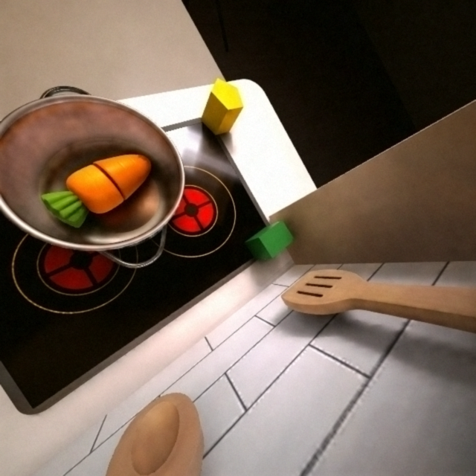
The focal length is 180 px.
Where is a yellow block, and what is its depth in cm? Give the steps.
Position in the image: (224, 103)
Edge pixels: (207, 101), (237, 116)
Size in pixels = sqrt((237 - 207)^2 + (116 - 101)^2) = 34 px
True size ≈ 3.9 cm
Depth = focal length * true size / size in pixels = 180 * 3.9 / 34 = 20.6 cm
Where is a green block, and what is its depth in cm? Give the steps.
Position in the image: (280, 239)
Edge pixels: (252, 253), (287, 229)
Size in pixels = sqrt((287 - 252)^2 + (253 - 229)^2) = 42 px
True size ≈ 5.1 cm
Depth = focal length * true size / size in pixels = 180 * 5.1 / 42 = 21.9 cm
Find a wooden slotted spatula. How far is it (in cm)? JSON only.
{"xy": [423, 306], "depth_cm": 6.9}
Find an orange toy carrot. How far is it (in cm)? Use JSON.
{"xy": [133, 169], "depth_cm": 16.5}
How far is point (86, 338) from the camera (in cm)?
15.9
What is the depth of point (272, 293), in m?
0.208
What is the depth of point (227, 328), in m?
0.188
